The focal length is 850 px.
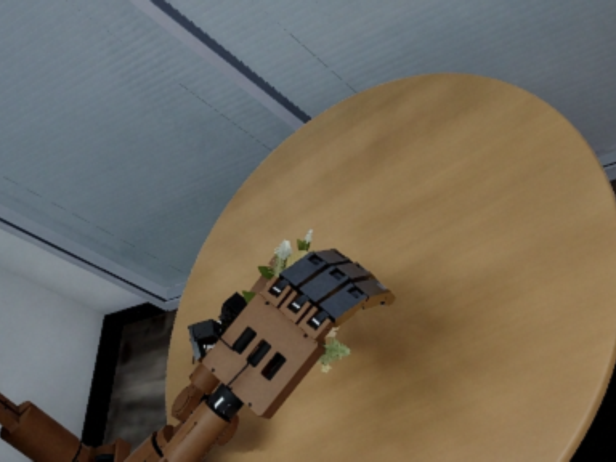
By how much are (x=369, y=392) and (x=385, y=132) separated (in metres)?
0.547

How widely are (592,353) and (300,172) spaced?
0.795 metres

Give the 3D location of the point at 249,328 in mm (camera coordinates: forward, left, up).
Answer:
(1151, 79, -132)

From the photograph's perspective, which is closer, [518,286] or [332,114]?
[518,286]

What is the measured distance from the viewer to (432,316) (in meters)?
1.480

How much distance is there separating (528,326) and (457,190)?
31.4 cm

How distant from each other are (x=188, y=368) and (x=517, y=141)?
830mm

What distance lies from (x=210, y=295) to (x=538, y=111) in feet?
2.621

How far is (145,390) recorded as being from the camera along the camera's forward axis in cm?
306.6

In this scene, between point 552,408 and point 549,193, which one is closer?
point 552,408

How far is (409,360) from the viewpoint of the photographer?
1472 millimetres

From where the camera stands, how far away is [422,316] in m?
1.493

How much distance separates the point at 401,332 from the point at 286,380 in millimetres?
446

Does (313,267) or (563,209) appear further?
(563,209)

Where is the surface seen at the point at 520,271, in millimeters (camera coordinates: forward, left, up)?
(1408, -347, -67)

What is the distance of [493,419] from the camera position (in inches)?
52.25

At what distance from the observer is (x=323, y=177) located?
5.938ft

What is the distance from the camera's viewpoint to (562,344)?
1.309m

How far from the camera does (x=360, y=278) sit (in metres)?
1.202

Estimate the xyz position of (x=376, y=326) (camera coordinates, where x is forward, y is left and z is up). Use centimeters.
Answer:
(154.9, -12.3, -17.3)

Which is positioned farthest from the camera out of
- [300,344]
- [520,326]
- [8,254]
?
[8,254]

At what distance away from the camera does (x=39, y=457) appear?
1.535 m

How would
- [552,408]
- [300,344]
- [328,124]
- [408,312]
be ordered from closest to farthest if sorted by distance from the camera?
[300,344] < [552,408] < [408,312] < [328,124]
